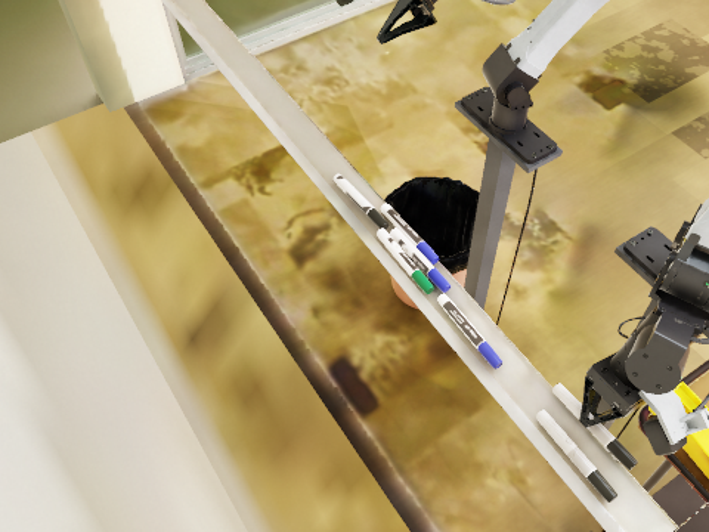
Please tell me the depth of the green marker at column 403, row 260 as seen from the camera. Measure in feet. -> 3.6 ft
What's farther from the viewpoint: the point at column 612, row 266 or the black marker at column 562, row 439? -> The point at column 612, row 266
How far is the point at column 476, row 151 from where the picture was taken in feet? -> 7.8 ft
Camera distance of the point at column 646, row 89 in feet? -> 8.3 ft
How far away does the blue marker at column 446, row 303 sit from the point where this was shot in feet? -> 3.4 ft
How far does the camera sit from the point at column 439, row 432 in feet? -> 5.8 ft
